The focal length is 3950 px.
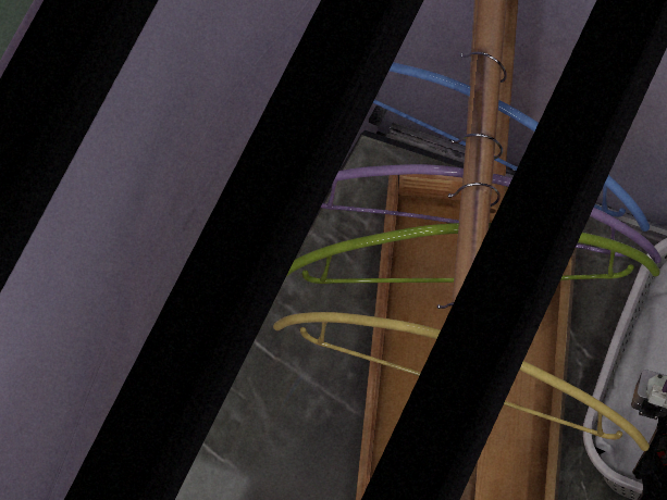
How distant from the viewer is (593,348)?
472.3 cm

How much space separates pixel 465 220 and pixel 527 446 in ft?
1.874

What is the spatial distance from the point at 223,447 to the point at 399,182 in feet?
1.326

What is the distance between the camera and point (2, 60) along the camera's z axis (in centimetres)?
419.0

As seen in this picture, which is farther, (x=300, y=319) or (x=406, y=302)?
(x=406, y=302)

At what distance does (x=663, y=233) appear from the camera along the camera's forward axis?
4808 millimetres

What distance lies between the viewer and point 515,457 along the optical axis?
4641 millimetres

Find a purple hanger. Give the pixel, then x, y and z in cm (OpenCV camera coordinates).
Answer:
[403,171], at (7.5, -8.5, 428.0)

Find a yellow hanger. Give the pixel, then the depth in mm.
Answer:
(350, 317), 4204 mm

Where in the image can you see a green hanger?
[297,261]

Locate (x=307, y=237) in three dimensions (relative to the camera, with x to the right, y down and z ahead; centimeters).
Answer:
(-3.2, -1.5, 479.6)

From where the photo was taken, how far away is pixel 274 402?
4.682 m

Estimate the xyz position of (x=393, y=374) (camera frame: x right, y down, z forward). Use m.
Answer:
(0.071, 0.148, 4.695)

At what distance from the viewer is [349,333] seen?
473.0 centimetres

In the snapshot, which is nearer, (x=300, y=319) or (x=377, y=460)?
(x=300, y=319)

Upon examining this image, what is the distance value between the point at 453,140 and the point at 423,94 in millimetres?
620

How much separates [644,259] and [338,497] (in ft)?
1.746

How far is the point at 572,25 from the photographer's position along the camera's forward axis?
456.4cm

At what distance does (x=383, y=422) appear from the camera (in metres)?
4.663
